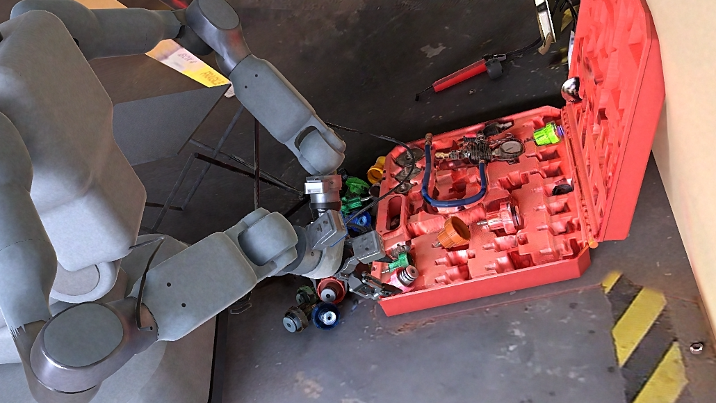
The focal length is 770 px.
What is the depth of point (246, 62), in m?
1.592
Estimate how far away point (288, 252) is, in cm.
115.5
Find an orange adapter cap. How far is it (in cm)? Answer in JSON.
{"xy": [452, 227], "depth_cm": 157.9}
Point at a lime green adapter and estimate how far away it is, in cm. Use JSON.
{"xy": [552, 131], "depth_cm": 175.5}
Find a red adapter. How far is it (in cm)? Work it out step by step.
Location: (506, 218)
Edge pixels: (489, 211), (521, 223)
Apparent size = sqrt((521 - 489)^2 + (223 - 211)^2) = 34 px
True size: about 6.9 cm
Depth = focal length * true size / apparent size = 770 * 6.9 / 34 = 156.3 cm
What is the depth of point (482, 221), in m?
1.616
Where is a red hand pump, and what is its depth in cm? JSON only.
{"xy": [493, 67], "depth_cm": 211.4}
